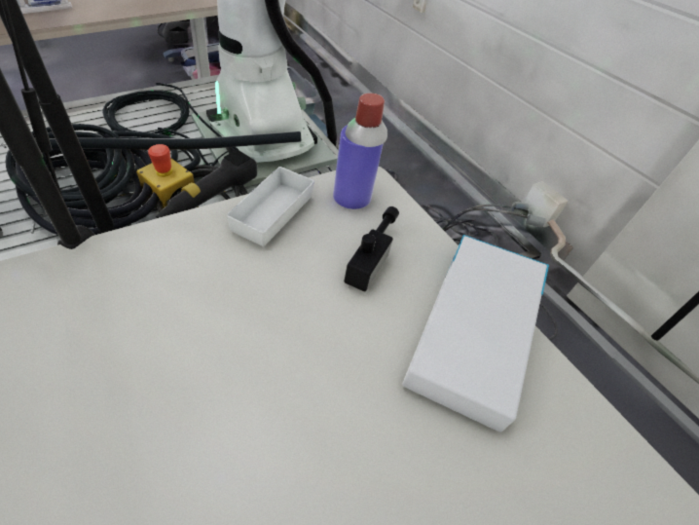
**Is the black clamp at pixel (377, 241) more distant from the camera than 1000 millimeters?
a) Yes b) No**
b

**Where along the depth axis is the spot at pixel (500, 356), counting from the camera?
a) 911 millimeters b) 447 millimeters**
b

**Of the two, the white tray at pixel (272, 201) and the flat box at pixel (455, 356), which is closest to the camera?
a) the flat box b) the white tray**
a

**What's the depth to the spray can at pixel (365, 139)?
a) 260 millimeters b) 1121 millimeters c) 540 millimeters**
c

**Is the spot at pixel (88, 297) at less than 700 millimeters from the camera?
a) No b) Yes**
b

**Work out how far the spot at pixel (170, 307) is from the camera's viewpoint.
a) 469 millimeters b) 306 millimeters c) 718 millimeters**
a

